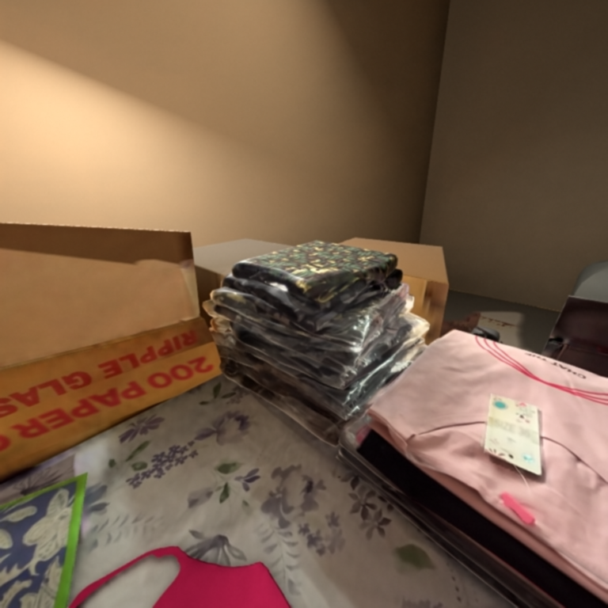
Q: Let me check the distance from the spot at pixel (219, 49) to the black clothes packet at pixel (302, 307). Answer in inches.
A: about 51.1 inches
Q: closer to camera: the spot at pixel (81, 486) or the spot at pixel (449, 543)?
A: the spot at pixel (449, 543)
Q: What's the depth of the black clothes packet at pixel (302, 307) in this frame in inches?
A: about 14.0 inches
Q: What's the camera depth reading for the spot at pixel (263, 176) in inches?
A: about 53.3 inches
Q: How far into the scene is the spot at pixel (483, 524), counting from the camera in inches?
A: about 9.2 inches
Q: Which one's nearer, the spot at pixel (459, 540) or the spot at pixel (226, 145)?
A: the spot at pixel (459, 540)
